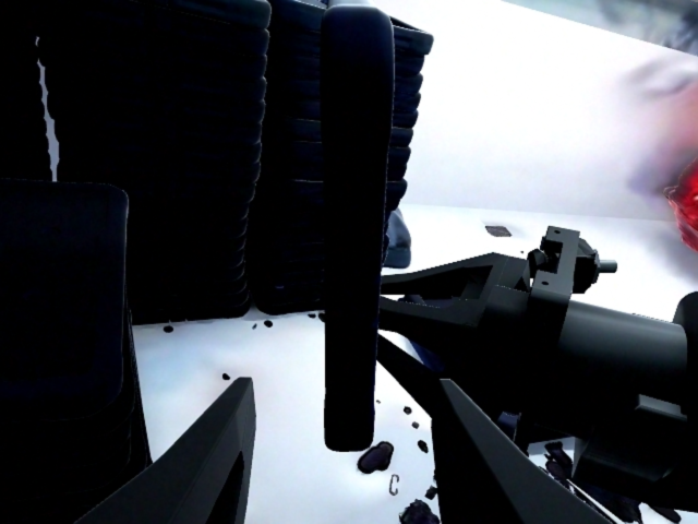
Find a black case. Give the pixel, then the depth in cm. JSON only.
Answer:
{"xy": [106, 447], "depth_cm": 23.9}

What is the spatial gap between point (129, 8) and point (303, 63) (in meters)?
0.132

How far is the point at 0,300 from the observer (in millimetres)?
250

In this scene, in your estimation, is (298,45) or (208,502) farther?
(298,45)

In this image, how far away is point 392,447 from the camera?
1.392 feet

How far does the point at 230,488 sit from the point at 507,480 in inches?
2.07

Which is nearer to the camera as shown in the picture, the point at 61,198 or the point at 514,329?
the point at 514,329

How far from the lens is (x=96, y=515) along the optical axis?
0.062 m

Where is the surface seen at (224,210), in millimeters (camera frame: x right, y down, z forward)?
(-103, -43, 426)

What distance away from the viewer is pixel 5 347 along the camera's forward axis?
8.90 inches

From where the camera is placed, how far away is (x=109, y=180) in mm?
379

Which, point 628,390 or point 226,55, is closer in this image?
point 628,390

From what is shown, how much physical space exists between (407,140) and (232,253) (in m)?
0.196

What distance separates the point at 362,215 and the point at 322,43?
42 millimetres

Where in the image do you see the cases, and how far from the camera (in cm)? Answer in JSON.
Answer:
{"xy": [200, 252], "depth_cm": 45.2}

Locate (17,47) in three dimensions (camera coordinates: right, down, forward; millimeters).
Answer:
(-245, -158, 381)

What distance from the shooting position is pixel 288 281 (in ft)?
1.715

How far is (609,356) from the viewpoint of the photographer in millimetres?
196

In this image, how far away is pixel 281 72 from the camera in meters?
0.411
